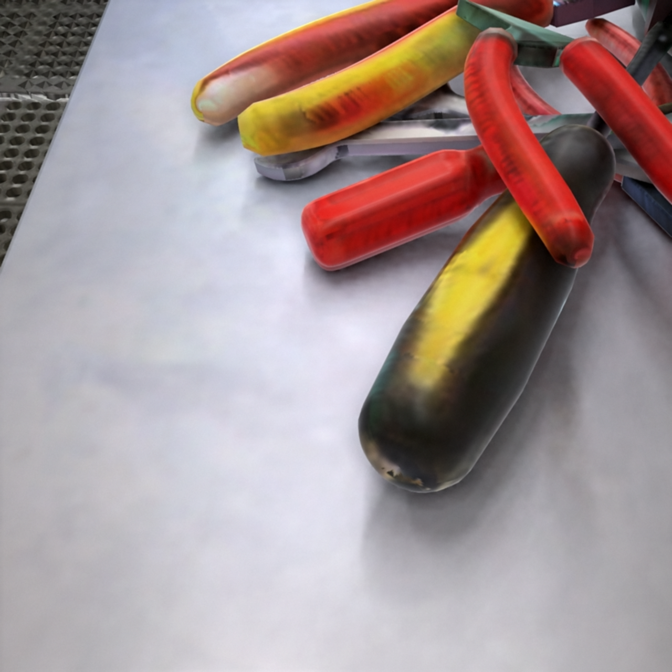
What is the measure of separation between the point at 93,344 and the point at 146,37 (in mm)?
160

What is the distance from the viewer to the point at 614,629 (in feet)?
0.741

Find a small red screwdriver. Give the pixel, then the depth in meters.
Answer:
(431, 187), 0.295 meters

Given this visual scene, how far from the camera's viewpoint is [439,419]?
225 millimetres

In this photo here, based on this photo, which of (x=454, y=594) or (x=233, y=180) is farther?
(x=233, y=180)

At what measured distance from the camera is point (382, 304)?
298 millimetres

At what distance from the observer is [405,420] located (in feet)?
0.741

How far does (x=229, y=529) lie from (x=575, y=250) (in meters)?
0.100

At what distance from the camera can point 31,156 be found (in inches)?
73.39

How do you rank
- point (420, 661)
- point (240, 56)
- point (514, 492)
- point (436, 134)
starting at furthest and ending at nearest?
point (240, 56) > point (436, 134) > point (514, 492) > point (420, 661)

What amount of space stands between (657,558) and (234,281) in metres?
0.137

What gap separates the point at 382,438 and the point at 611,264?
11.0 centimetres

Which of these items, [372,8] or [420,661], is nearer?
[420,661]

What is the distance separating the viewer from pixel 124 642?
229mm

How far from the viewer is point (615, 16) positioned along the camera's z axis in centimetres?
40.0

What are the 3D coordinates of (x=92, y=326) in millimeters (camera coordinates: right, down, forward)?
(-67, -3, 297)

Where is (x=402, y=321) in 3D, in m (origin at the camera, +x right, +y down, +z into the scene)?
(0.018, -0.004, 0.293)

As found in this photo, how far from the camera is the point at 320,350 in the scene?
286 millimetres
